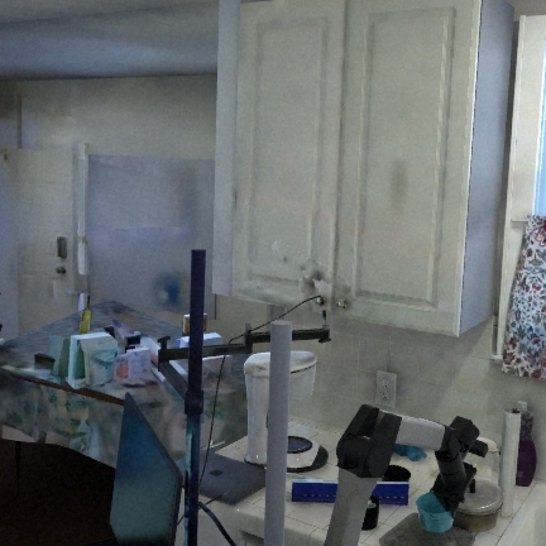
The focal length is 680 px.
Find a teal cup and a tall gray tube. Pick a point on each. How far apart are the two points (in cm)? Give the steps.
Teal cup: pixel (426, 509), depth ≈ 169.2 cm
Tall gray tube: pixel (511, 430), depth ≈ 179.9 cm
Gap across the image ≈ 29.1 cm
Depth gap = 179.9 − 169.2 = 10.7 cm
Total distance = √(gap across the image² + depth gap²) = √(29.1² + 10.7²) = 31.0 cm
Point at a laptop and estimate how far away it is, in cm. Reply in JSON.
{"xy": [149, 489], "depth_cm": 114.5}
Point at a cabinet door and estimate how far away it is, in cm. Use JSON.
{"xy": [276, 48], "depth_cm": 201.2}
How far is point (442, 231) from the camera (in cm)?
178.9
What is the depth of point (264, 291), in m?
2.098
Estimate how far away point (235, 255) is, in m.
2.144
